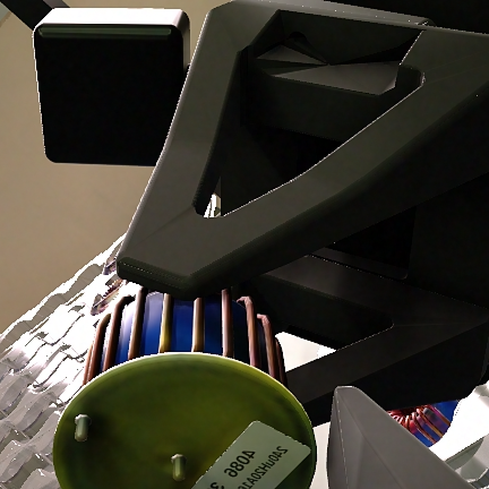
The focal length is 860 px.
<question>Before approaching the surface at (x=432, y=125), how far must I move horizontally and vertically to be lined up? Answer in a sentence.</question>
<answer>Translate 45 millimeters right and 25 millimeters up.</answer>
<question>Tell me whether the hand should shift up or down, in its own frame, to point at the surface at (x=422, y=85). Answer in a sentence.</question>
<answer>The gripper should go up.</answer>
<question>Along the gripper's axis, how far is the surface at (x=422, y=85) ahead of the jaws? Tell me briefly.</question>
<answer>Roughly 53 millimeters.</answer>
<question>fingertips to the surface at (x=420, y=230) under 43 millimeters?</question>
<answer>No.</answer>
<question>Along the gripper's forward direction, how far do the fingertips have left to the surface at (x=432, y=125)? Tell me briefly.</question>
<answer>Around 43 millimeters forward.</answer>
